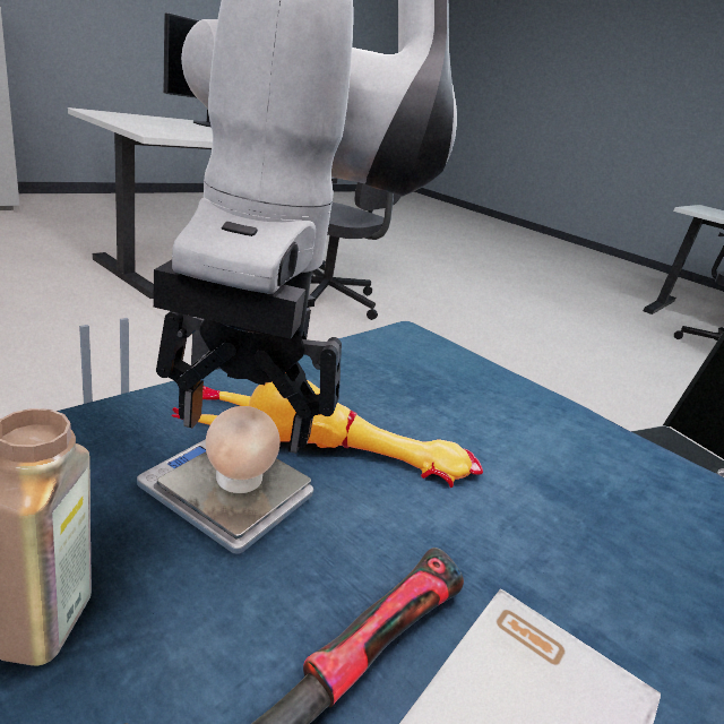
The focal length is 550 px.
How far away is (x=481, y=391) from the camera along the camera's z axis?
2.540 feet

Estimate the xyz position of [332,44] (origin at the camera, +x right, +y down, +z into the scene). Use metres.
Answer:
(-0.017, -0.184, 0.319)

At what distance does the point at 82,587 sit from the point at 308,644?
15.6 cm

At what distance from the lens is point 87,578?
1.205 ft

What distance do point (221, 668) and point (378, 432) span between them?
0.281 m

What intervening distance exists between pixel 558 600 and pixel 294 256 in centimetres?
35.5

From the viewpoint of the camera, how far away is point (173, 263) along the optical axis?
32.4 cm

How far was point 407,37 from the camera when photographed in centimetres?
42.4

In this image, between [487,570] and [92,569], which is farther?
[487,570]

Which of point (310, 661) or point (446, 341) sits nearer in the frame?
point (310, 661)

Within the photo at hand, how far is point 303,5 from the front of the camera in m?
0.304

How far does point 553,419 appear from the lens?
0.741 meters

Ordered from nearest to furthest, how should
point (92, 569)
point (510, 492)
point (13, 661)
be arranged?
point (13, 661), point (92, 569), point (510, 492)

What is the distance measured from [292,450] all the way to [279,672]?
0.537 feet

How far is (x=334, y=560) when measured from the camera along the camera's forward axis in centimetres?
45.4

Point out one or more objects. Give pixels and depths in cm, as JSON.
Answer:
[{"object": "light ball", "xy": [250, 450], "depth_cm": 44.7}, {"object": "digital scale", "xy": [183, 472], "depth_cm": 49.0}, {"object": "yellow rubber chicken", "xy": [445, 462], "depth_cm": 57.5}]

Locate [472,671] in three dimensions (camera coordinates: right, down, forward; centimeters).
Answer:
(5.9, 16.7, 29.6)

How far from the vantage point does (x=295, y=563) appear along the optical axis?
0.444 metres
